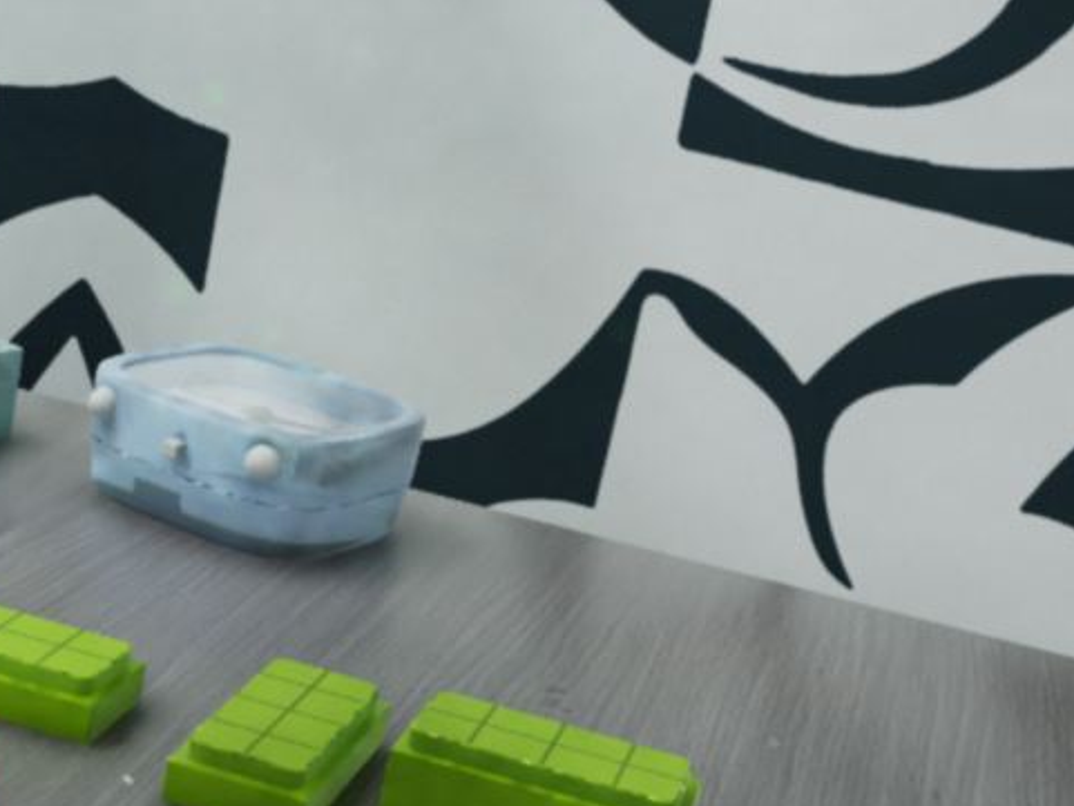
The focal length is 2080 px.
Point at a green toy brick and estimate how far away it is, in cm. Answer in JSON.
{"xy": [521, 800], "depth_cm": 43.7}
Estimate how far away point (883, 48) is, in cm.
70.5
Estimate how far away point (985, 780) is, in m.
0.54
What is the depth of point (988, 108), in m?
0.70
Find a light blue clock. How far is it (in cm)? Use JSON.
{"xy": [284, 469], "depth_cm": 59.8}
